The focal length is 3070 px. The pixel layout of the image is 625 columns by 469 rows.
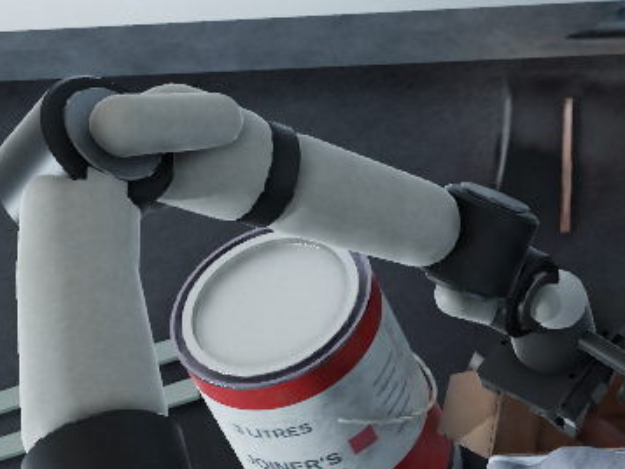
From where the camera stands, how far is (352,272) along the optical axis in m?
2.084

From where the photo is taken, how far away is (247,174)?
71.52 inches

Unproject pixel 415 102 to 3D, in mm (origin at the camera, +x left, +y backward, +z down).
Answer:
(-84, -2492, -107)

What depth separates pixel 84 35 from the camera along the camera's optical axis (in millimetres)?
2627

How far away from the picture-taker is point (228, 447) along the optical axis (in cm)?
231.5

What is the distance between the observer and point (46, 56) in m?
2.641

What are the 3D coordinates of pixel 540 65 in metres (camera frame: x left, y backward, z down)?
(-0.184, -2.472, -0.137)

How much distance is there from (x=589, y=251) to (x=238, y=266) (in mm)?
322

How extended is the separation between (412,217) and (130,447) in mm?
324

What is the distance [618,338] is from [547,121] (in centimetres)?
38.5

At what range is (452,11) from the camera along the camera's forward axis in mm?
2493

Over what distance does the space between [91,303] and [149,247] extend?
2.655 ft

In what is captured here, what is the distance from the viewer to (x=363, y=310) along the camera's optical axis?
2.059 metres

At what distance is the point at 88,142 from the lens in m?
1.741
